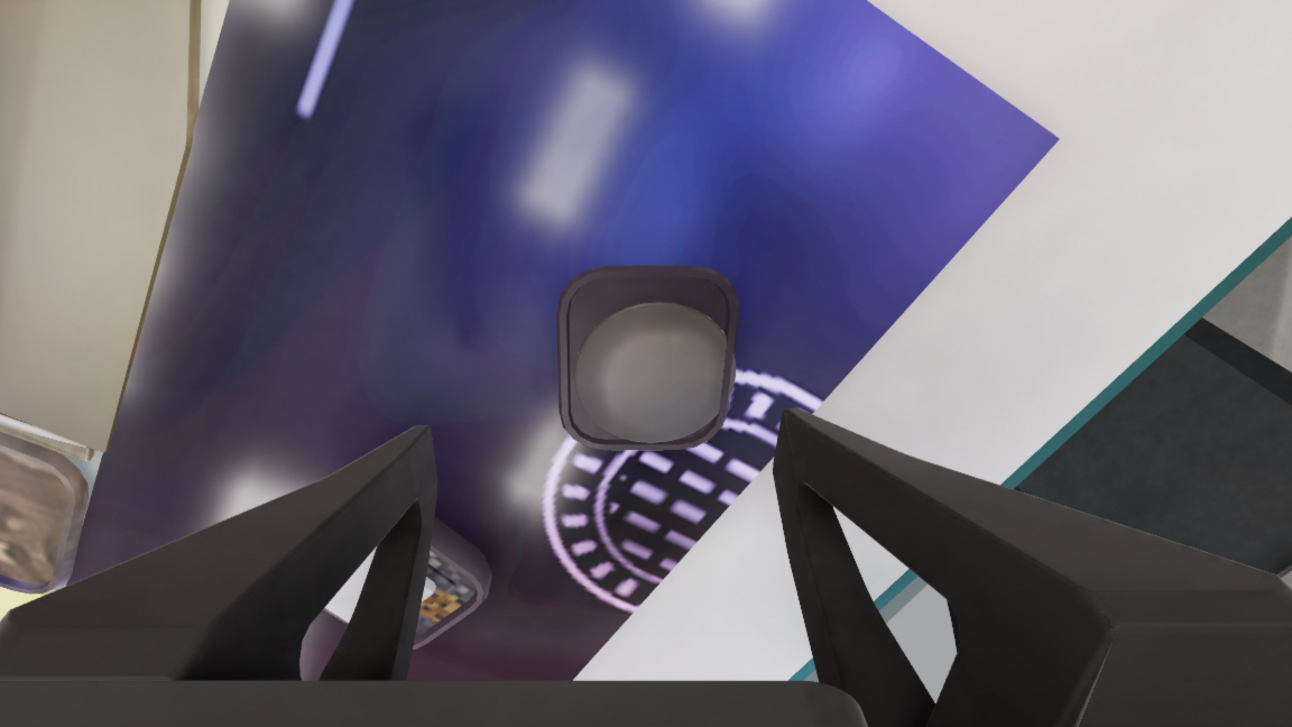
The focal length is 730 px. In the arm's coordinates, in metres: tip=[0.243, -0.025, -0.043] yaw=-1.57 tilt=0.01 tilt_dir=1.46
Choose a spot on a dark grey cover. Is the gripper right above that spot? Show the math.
Dark grey cover: pixel (633, 384)
Spot straight below the gripper: (603, 387)
Gap right in the picture ~ 0.006 m
Gap up in the picture ~ 0.001 m
Picture right, in the arm's axes = (cos(yaw), sin(yaw)) = (cos(-1.57), sin(-1.57)) = (0.001, -1.000)
Picture up, in the arm's axes = (-sin(yaw), cos(yaw)) = (1.000, 0.001)
Move = gap right * picture right + gap up * picture up = 0.006 * (0.001, -1.000) + 0.001 * (1.000, 0.001) = (0.001, -0.006) m
Goal = tip + move = (0.243, -0.025) + (0.001, -0.006) = (0.244, -0.031) m
Length of the move = sqrt(0.001**2 + (-0.006)**2) = 0.006 m
Lined up (within 0.02 m)? 0.006 < 0.02, so yes
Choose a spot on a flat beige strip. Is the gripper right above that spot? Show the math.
Flat beige strip: pixel (48, 298)
Spot straight below the gripper: (603, 387)
Gap right in the picture ~ -0.112 m
Gap up in the picture ~ 0.017 m
Picture right, in the arm's axes = (cos(yaw), sin(yaw)) = (cos(-1.57), sin(-1.57)) = (0.001, -1.000)
Picture up, in the arm's axes = (-sin(yaw), cos(yaw)) = (1.000, 0.001)
Move = gap right * picture right + gap up * picture up = -0.112 * (0.001, -1.000) + 0.017 * (1.000, 0.001) = (0.017, 0.112) m
Goal = tip + move = (0.243, -0.025) + (0.017, 0.112) = (0.260, 0.087) m
Length of the move = sqrt(0.017**2 + 0.112**2) = 0.113 m
Lined up (within 0.02 m)? 0.113 >= 0.02, so no
